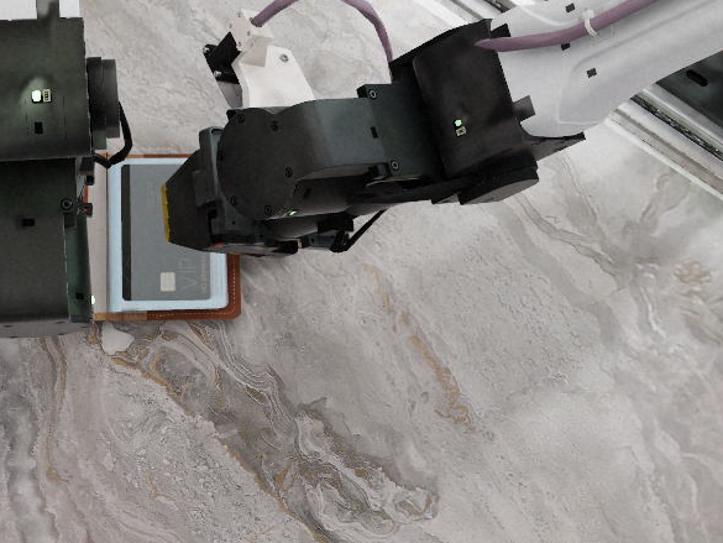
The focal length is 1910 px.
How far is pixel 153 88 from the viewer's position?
1208 millimetres

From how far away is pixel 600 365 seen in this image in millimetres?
1209

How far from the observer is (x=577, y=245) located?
48.10 inches

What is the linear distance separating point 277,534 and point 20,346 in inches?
7.66

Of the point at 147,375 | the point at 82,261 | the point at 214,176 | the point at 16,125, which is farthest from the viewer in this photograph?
the point at 147,375

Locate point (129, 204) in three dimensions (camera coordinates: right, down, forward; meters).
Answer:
(-0.143, -0.041, 1.176)

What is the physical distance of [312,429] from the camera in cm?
118.0

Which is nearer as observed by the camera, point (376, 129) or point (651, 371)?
point (376, 129)

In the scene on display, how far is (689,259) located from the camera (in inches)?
48.38

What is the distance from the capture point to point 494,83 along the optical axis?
943 mm

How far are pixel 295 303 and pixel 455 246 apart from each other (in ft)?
0.356

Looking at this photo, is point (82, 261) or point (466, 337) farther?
point (466, 337)

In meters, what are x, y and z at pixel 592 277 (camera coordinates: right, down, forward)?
(0.148, 0.004, 1.219)

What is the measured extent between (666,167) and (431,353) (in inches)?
7.84

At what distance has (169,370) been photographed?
3.859 feet

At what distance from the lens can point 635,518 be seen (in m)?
1.193

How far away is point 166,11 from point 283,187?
0.309 m
